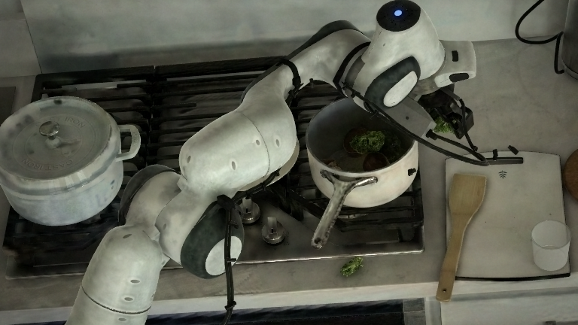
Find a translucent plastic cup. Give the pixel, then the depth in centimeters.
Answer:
(552,258), 260.1 centimeters

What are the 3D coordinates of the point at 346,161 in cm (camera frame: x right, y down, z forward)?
(10.7, -0.2, 280.3)

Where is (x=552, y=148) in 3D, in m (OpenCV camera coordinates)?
(0.497, -0.026, 2.849)

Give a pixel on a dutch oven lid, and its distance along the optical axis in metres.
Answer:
[31, 158], 2.743 metres

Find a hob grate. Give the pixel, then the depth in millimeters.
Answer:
(104, 75), 3062 millimeters

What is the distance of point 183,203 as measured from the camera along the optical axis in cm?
223.2

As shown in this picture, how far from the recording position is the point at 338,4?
3.02 metres

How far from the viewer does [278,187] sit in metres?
2.79

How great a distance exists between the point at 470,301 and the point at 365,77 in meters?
0.56

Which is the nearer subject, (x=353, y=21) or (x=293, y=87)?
(x=293, y=87)

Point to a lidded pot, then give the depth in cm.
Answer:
[88, 204], 274.0 cm

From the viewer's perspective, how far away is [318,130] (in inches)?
109.32

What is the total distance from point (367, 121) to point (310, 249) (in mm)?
272

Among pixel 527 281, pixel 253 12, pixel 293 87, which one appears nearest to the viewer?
pixel 293 87

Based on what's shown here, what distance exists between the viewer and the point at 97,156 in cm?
270.6

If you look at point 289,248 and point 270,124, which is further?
point 289,248

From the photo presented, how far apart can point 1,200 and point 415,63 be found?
94.5 cm

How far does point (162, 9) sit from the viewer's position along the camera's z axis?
9.936 feet

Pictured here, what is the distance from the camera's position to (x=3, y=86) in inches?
123.72

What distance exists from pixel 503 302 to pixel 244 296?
0.47 meters

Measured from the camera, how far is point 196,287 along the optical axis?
2.70m

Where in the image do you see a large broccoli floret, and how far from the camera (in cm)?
(372, 141), 275.9 cm
